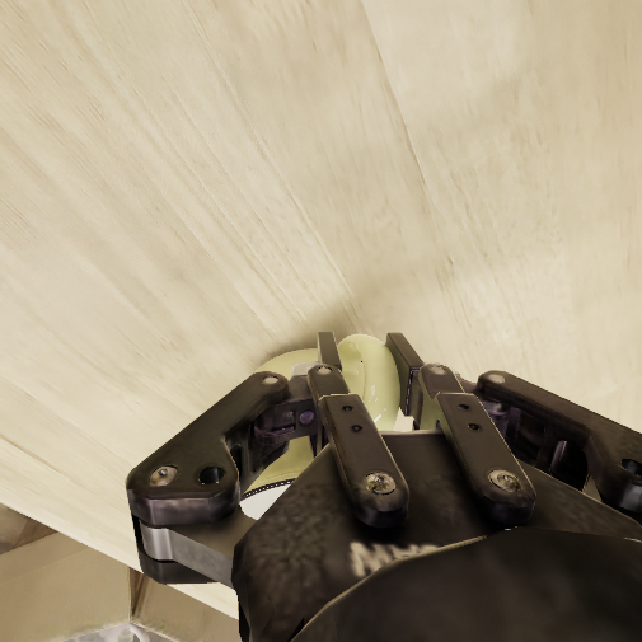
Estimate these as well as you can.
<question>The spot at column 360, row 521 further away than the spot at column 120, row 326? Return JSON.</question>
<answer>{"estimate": false}</answer>
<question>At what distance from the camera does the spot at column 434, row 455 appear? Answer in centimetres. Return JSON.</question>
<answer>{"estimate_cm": 9.5}</answer>
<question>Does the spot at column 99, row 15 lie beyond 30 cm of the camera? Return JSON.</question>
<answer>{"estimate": false}</answer>
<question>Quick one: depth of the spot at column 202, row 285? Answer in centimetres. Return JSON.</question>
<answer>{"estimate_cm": 19.0}</answer>
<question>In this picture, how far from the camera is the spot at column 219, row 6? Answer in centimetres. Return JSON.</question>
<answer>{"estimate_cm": 12.7}</answer>
